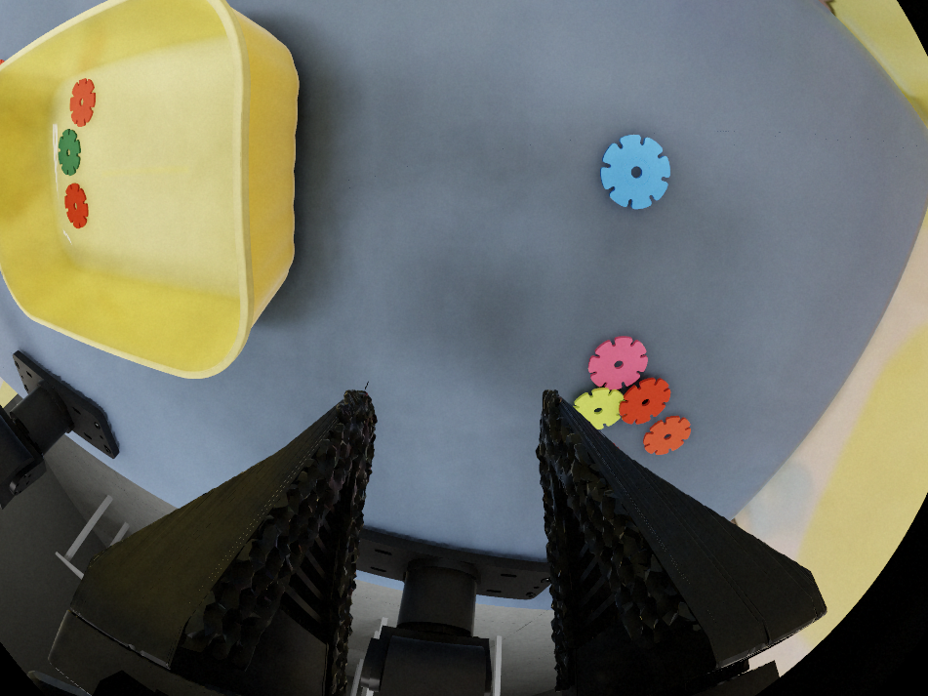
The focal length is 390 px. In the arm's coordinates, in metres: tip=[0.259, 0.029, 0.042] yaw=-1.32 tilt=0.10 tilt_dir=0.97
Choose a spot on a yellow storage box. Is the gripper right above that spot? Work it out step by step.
Yellow storage box: pixel (171, 73)
Where the gripper would land: (472, 277)
Gap right in the image ≈ -0.160 m
Gap up in the image ≈ 0.114 m
Image right, in the arm's axes = (cos(yaw), sin(yaw)) = (cos(-1.32), sin(-1.32)) = (0.248, -0.969)
Image up, in the arm's axes = (-sin(yaw), cos(yaw)) = (0.969, 0.248)
Move = gap right × image right + gap up × image up = -0.160 × (0.248, -0.969) + 0.114 × (0.969, 0.248) = (0.071, 0.183) m
Target = tip + move = (0.259, 0.029) + (0.071, 0.183) = (0.330, 0.212) m
Length of the move = √(0.071² + 0.183²) = 0.196 m
Lined up (within 0.02 m)? 0.196 ≥ 0.02, so no
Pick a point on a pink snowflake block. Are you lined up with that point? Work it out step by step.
Pink snowflake block: pixel (633, 356)
Where the gripper would land: (472, 277)
Gap right in the image ≈ 0.086 m
Gap up in the image ≈ -0.039 m
Image right, in the arm's axes = (cos(yaw), sin(yaw)) = (cos(-1.32), sin(-1.32)) = (0.248, -0.969)
Image up, in the arm's axes = (-sin(yaw), cos(yaw)) = (0.969, 0.248)
Move = gap right × image right + gap up × image up = 0.086 × (0.248, -0.969) + (-0.039) × (0.969, 0.248) = (-0.016, -0.093) m
Target = tip + move = (0.259, 0.029) + (-0.016, -0.093) = (0.243, -0.064) m
Length of the move = √((-0.016)² + (-0.093)²) = 0.094 m
Lined up (within 0.02 m)? 0.094 ≥ 0.02, so no
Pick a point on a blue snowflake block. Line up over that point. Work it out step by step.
Blue snowflake block: pixel (625, 164)
Where the gripper would land: (472, 277)
Gap right in the image ≈ 0.064 m
Gap up in the image ≈ 0.058 m
Image right, in the arm's axes = (cos(yaw), sin(yaw)) = (cos(-1.32), sin(-1.32)) = (0.248, -0.969)
Image up, in the arm's axes = (-sin(yaw), cos(yaw)) = (0.969, 0.248)
Move = gap right × image right + gap up × image up = 0.064 × (0.248, -0.969) + 0.058 × (0.969, 0.248) = (0.072, -0.048) m
Target = tip + move = (0.259, 0.029) + (0.072, -0.048) = (0.331, -0.019) m
Length of the move = √(0.072² + (-0.048)²) = 0.087 m
Lined up to begin with (within 0.02 m)? 0.087 ≥ 0.02, so no
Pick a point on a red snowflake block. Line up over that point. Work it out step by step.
Red snowflake block: pixel (630, 415)
Where the gripper would land: (472, 277)
Gap right in the image ≈ 0.094 m
Gap up in the image ≈ -0.077 m
Image right, in the arm's axes = (cos(yaw), sin(yaw)) = (cos(-1.32), sin(-1.32)) = (0.248, -0.969)
Image up, in the arm's axes = (-sin(yaw), cos(yaw)) = (0.969, 0.248)
Move = gap right × image right + gap up × image up = 0.094 × (0.248, -0.969) + (-0.077) × (0.969, 0.248) = (-0.051, -0.110) m
Target = tip + move = (0.259, 0.029) + (-0.051, -0.110) = (0.208, -0.081) m
Length of the move = √((-0.051)² + (-0.110)²) = 0.121 m
Lined up to begin with (within 0.02 m)? 0.121 ≥ 0.02, so no
